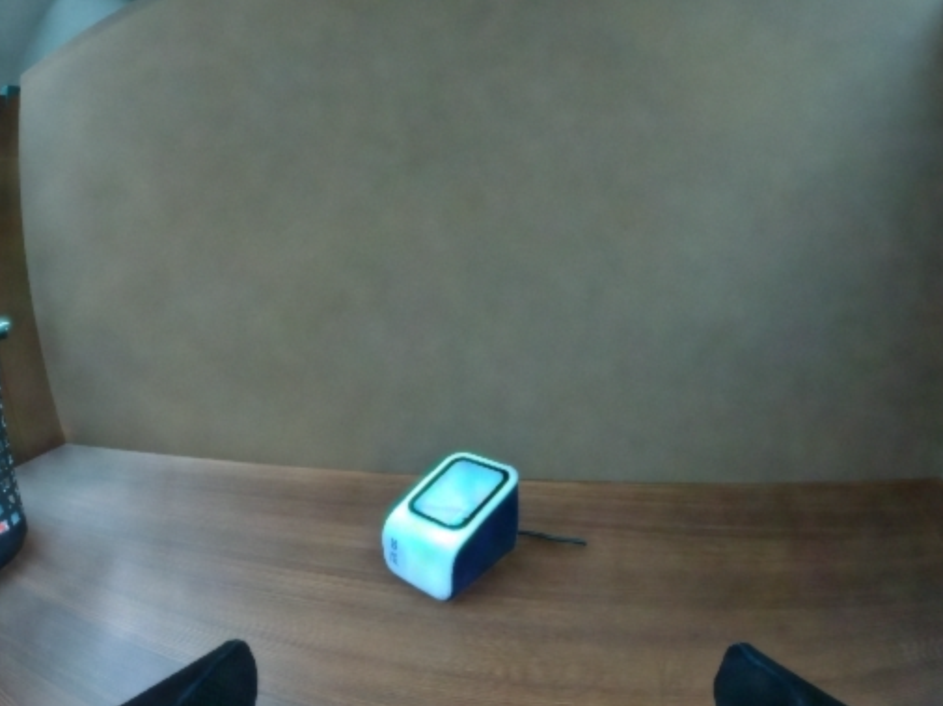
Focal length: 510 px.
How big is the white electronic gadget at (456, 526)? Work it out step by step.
True size: about 14.3 cm
Edge pixels: (404, 579), (514, 469)
Apparent size = sqrt((514 - 404)^2 + (579 - 469)^2) = 156 px
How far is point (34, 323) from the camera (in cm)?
70.2
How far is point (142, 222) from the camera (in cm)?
60.5
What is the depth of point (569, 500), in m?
0.591
